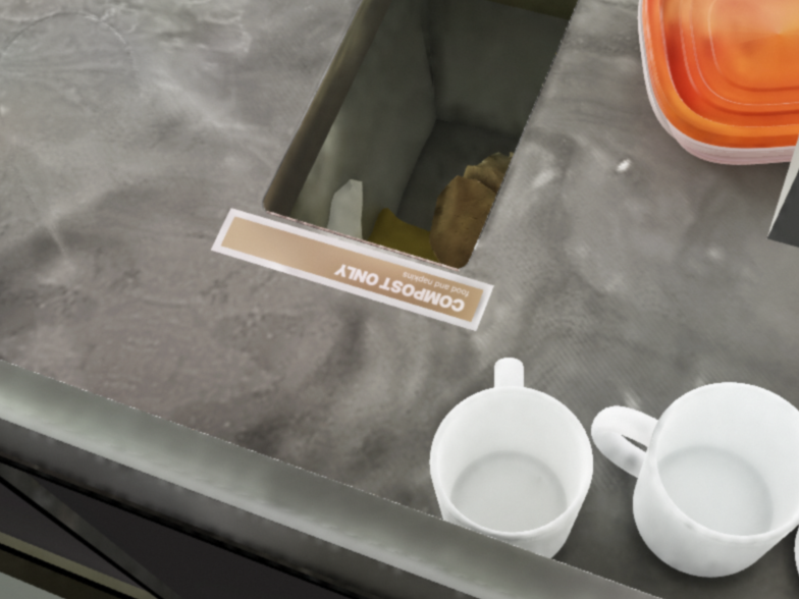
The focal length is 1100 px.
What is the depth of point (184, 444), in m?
0.553
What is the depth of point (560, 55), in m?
0.733
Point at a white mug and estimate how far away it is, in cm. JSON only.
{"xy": [720, 482], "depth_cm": 60.9}
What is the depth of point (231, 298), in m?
0.692
